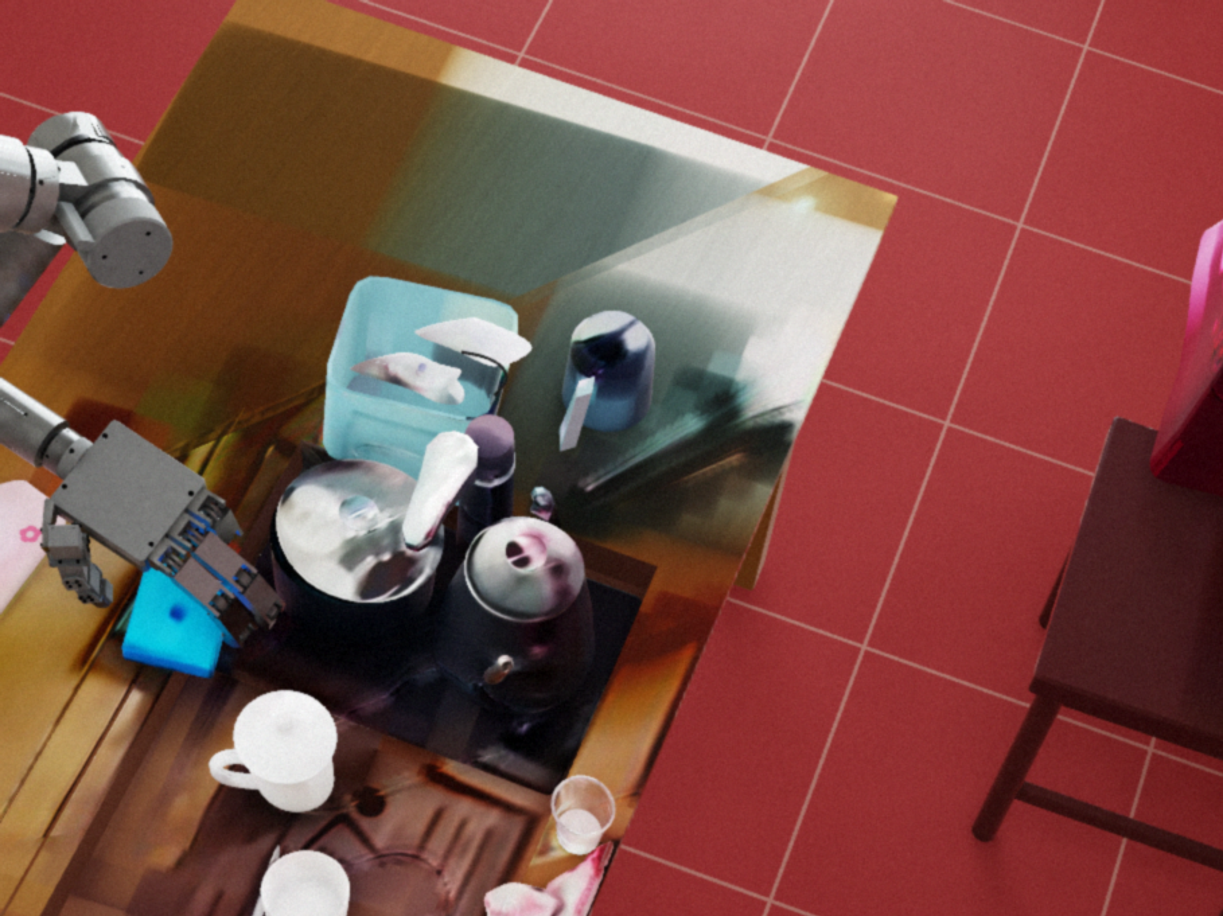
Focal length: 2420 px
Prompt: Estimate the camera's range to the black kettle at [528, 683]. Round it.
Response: 2.3 m.

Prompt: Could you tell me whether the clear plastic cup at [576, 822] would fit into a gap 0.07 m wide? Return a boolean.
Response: True

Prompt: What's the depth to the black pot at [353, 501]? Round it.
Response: 2.3 m.

